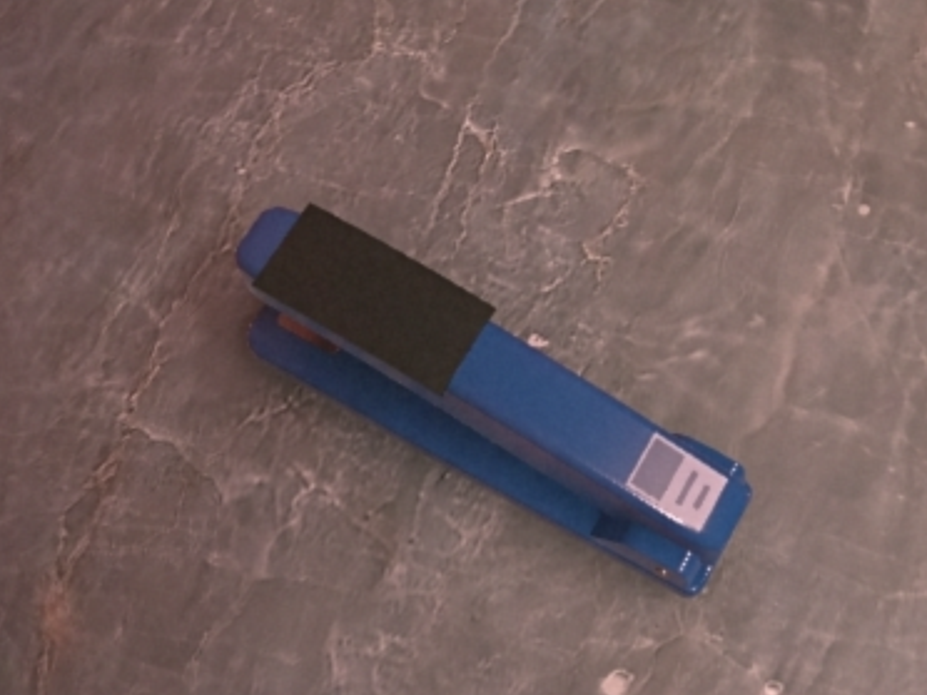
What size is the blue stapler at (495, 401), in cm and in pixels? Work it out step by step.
True size ~ 14.9 cm
Opposite edges: (234, 252), (730, 535)
Size in the image = sqrt((730 - 234)**2 + (535 - 252)**2) = 571 px
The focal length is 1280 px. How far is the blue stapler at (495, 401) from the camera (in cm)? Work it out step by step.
Depth = focal length * true size / size in the image = 1280 * 14.9 / 571 = 33.4 cm
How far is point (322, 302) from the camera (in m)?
0.319
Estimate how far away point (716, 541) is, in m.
0.330
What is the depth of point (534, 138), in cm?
40.1
